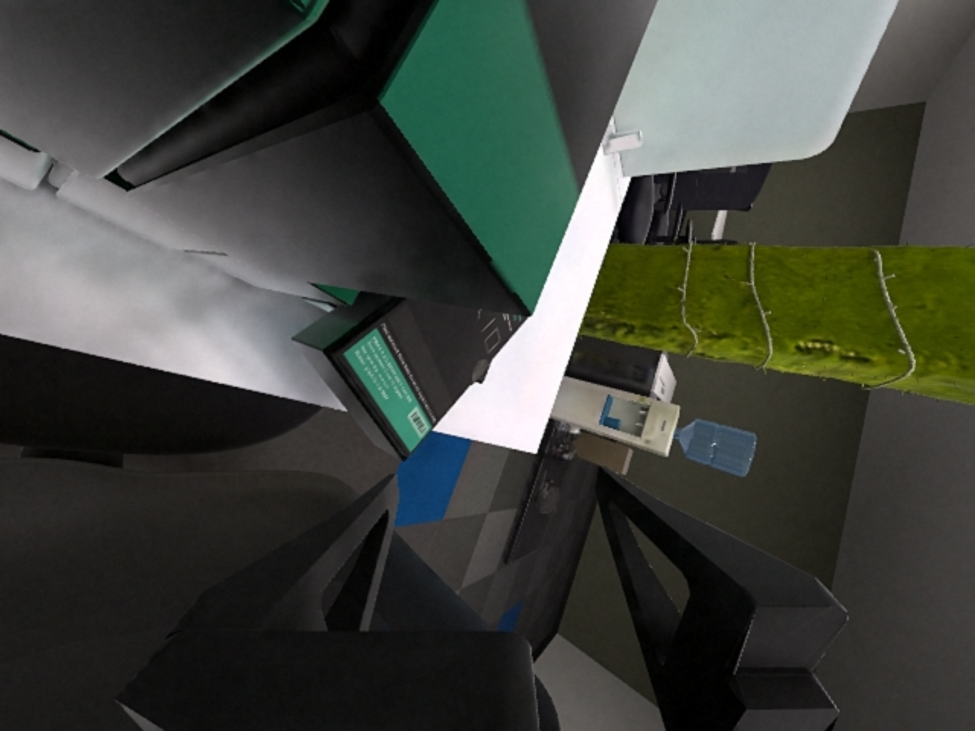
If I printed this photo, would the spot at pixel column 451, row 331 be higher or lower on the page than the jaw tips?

Higher.

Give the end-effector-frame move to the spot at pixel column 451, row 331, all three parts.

Left: 1.2 inches; up: 1.4 inches; forward: 4.6 inches.

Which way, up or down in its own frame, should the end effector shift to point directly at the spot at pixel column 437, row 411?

Down.

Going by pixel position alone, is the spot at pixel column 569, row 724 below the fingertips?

Yes.

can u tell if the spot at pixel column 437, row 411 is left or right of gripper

Left.

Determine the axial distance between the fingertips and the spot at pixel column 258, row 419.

10.6 inches.

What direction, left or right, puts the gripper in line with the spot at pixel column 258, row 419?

Left.

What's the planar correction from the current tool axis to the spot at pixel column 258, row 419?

Left: 12.8 inches; down: 5.4 inches.

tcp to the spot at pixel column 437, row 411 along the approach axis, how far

4.0 inches.

